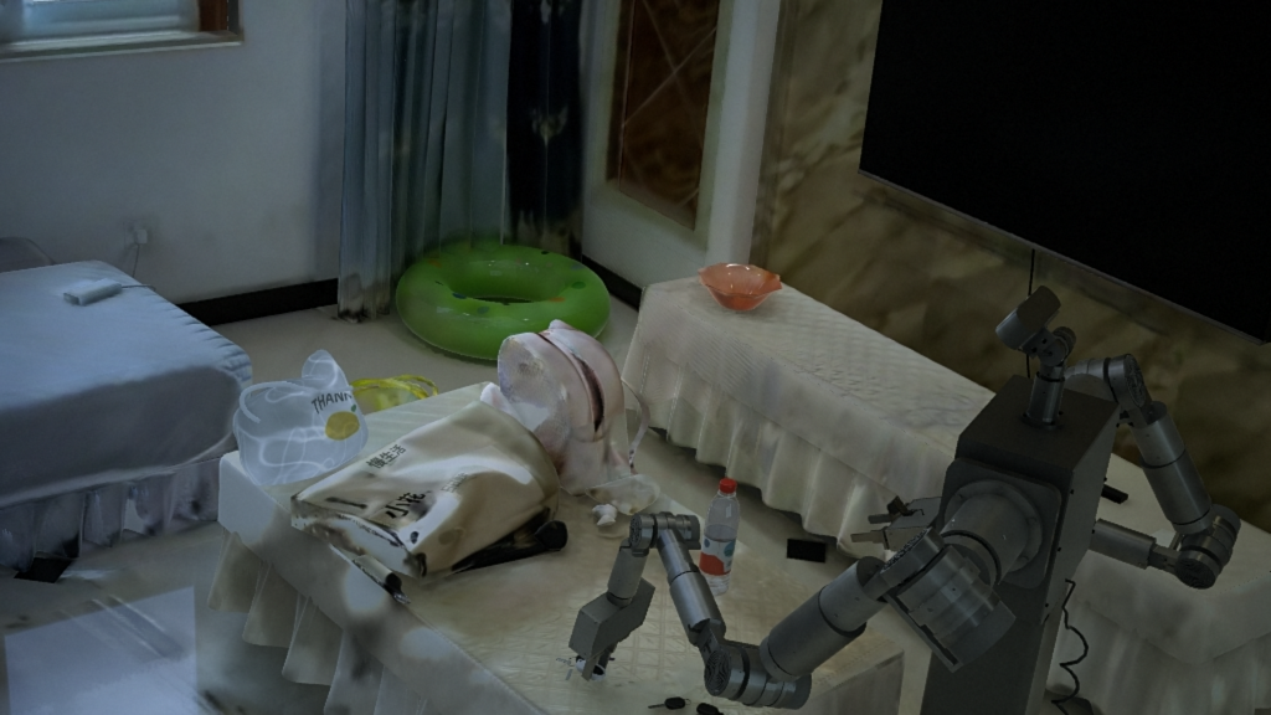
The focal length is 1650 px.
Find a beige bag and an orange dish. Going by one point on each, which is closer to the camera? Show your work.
Beige bag: at (492, 473), depth ≈ 316.3 cm
Orange dish: at (730, 292), depth ≈ 442.7 cm
Compare the depths: 316.3 < 442.7
Closer: beige bag
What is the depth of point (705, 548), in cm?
304.1
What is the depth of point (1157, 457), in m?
2.771
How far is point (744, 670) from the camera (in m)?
2.354
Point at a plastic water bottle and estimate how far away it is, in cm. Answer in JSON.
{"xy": [720, 574], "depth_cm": 304.9}
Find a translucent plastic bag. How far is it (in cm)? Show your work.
Pixel: (302, 435)
Edges: (239, 456), (353, 396)
Size in the image = √((353 - 239)² + (456 - 396)²) = 129 px
Physical size ≈ 25.6 cm
Depth = focal length · physical size / size in the image = 1650 · 25.6 / 129 = 327.4 cm
